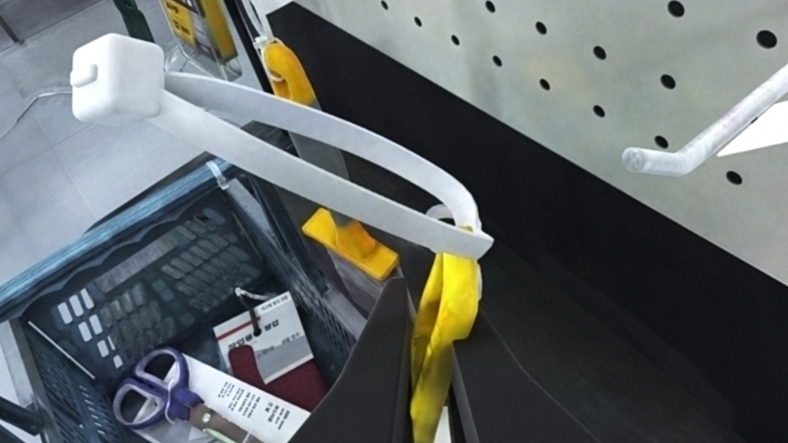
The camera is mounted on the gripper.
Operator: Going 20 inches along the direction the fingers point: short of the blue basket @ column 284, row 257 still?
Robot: no
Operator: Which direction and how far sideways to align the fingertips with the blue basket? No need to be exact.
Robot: 3 inches left or so.
